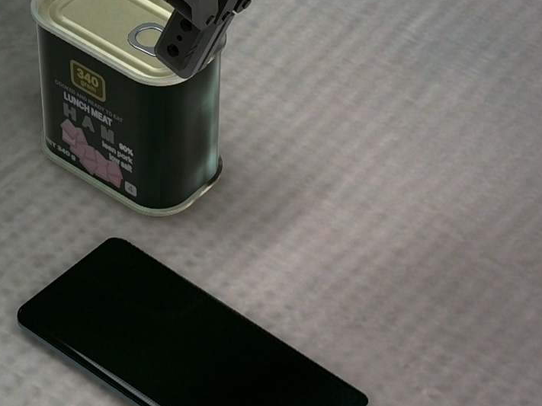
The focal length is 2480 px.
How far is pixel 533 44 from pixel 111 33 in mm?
258

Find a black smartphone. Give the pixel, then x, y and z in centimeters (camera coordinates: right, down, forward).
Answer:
(140, 333), at (-6.2, 6.2, 116.9)

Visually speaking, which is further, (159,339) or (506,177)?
(506,177)

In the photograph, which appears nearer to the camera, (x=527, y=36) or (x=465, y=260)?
(x=465, y=260)

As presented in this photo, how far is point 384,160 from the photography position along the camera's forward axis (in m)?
1.272

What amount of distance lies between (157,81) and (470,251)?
0.596ft

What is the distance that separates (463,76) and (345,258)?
0.151 meters

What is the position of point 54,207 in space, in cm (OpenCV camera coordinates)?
(-10.9, 0.2, 124.3)

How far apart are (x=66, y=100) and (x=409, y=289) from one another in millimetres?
194

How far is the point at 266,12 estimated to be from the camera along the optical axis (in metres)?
1.354

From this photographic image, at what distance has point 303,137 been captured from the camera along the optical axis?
1.283 metres

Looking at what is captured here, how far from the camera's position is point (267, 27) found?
1.345 m

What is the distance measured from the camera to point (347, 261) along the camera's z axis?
1.220m

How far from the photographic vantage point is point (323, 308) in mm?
1197

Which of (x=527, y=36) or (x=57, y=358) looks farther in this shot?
(x=527, y=36)

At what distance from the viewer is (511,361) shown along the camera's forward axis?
3.854ft

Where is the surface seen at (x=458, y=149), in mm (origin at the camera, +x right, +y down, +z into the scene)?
(97, -28, 1279)

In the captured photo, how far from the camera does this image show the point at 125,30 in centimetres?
120.6
